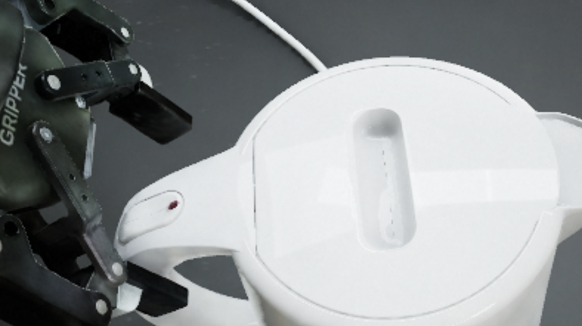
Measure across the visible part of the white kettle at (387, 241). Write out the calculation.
Physical span ≈ 13.4 cm
Edge pixels: (221, 152), (538, 323)
Apparent span = √((538 − 221)² + (323 − 152)²) = 360 px
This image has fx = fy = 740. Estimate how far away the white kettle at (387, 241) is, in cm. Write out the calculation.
Depth = focal length × physical span ÷ apparent span = 740 × 13.4 ÷ 360 = 27.5 cm
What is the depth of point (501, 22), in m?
0.518
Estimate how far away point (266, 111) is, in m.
0.299
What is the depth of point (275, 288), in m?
0.257
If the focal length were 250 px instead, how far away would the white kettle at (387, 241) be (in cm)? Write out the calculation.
Depth = focal length × physical span ÷ apparent span = 250 × 13.4 ÷ 360 = 9.3 cm
